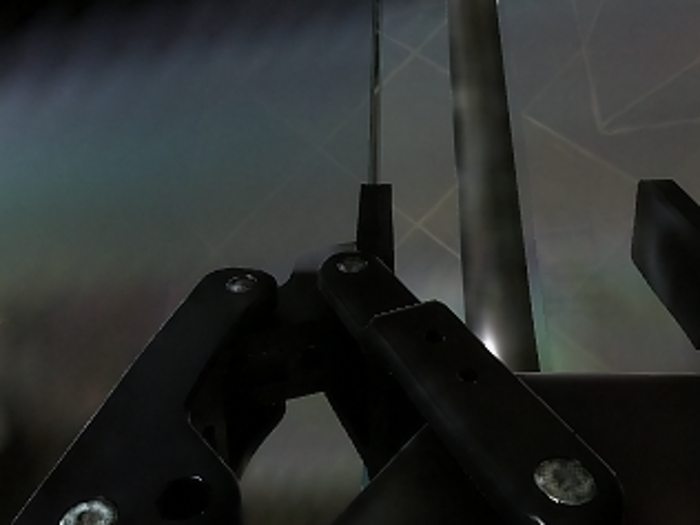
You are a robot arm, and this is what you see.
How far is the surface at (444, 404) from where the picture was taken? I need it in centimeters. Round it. 9 cm
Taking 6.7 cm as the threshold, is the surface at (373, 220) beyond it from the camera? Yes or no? yes
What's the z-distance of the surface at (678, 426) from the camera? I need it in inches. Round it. 4 in
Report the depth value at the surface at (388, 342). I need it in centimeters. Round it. 10 cm
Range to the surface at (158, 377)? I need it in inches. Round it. 4 in
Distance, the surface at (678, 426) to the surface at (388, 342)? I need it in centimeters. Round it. 4 cm
